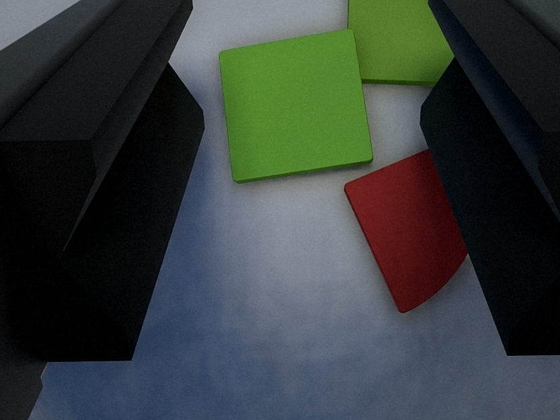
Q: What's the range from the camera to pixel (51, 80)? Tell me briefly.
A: Roughly 6.4 cm from the viewpoint.
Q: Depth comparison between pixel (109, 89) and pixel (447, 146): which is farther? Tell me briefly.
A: The farther one is pixel (447, 146).
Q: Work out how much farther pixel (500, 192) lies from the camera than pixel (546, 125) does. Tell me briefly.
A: Pixel (500, 192) sits 2.0 cm further back.
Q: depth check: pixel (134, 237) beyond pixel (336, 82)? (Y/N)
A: N.
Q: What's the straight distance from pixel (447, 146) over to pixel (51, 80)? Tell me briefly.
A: 5.0 cm
